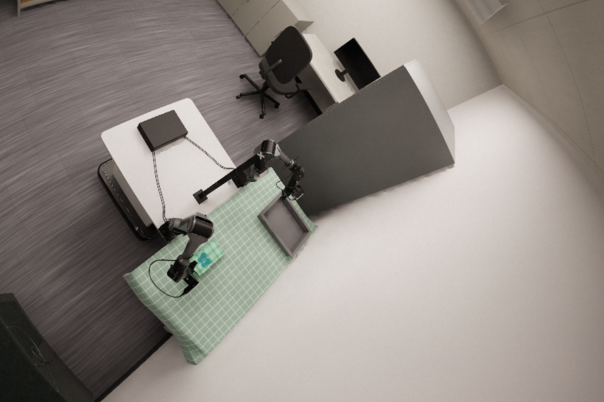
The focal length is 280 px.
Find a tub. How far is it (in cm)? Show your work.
Location: (284, 220)
Edge pixels: (269, 203), (301, 245)
Size in pixels = sqrt((301 - 269)**2 + (245 - 203)**2) = 53 px
Real size ~ 37.5 cm
Depth = focal length * real size / size in pixels = 280 * 37.5 / 53 = 198.1 cm
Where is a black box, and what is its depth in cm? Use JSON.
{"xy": [166, 130], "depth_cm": 150.6}
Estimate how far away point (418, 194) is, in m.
1.562
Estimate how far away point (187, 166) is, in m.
1.594
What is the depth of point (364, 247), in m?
1.442
